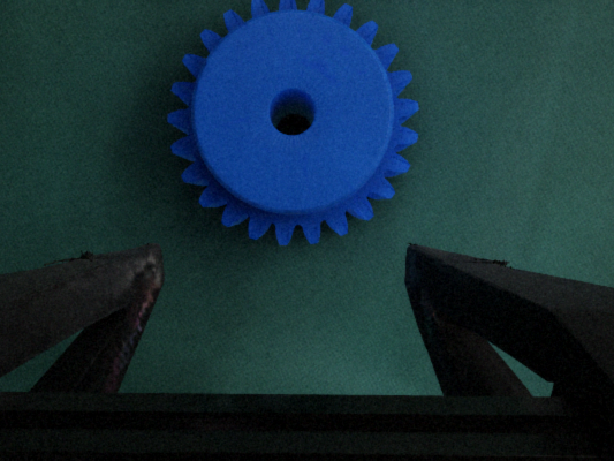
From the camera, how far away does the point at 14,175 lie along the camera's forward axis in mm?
206

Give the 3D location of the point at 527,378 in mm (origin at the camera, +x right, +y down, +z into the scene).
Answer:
(84, 57, 211)

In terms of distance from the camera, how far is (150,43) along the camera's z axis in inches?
8.05

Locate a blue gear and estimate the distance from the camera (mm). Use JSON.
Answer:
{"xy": [248, 144], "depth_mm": 161}

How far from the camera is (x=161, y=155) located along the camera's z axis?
0.677 feet

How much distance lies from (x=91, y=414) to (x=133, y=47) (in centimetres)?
16.6

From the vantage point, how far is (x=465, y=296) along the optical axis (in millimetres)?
109

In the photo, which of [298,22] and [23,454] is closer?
[23,454]

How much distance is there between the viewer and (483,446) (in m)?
0.068

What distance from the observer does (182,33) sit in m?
0.204

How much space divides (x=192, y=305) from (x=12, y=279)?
0.377 feet

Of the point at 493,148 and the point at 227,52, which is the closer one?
the point at 227,52

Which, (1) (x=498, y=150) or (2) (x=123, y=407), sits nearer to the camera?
(2) (x=123, y=407)

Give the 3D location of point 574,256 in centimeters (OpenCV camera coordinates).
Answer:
(10.1, 1.0, 20.9)

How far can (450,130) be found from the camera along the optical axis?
20.7 centimetres

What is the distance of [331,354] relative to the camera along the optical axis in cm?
21.0
